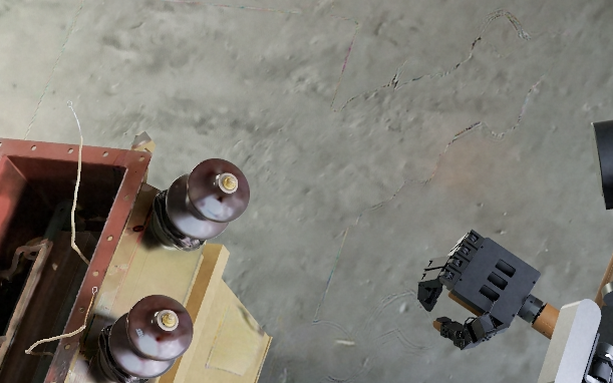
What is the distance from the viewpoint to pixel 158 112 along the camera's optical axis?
233.98 inches

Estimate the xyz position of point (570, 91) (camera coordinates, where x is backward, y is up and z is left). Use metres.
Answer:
(-5.474, 0.233, -0.616)

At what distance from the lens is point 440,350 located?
17.115 feet

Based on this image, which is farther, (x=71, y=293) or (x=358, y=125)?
(x=358, y=125)

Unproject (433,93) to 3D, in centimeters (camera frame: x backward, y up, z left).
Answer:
(-562.8, 23.5, -30.6)

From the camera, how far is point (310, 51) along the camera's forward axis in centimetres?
585.5

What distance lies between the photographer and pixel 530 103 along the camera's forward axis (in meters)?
5.500

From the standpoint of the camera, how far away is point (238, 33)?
598.5cm

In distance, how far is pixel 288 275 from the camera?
18.035ft

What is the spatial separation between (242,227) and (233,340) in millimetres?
510

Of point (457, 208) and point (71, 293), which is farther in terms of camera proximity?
point (457, 208)

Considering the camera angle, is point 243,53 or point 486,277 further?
point 243,53

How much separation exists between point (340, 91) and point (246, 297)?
0.591m

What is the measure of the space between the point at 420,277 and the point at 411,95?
52.3cm

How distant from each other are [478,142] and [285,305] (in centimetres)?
59.1

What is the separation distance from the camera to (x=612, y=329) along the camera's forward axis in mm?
3547

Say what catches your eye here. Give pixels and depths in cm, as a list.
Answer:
- brown insulator (145, 358): 453.7 cm

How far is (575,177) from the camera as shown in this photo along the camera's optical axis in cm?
533.5
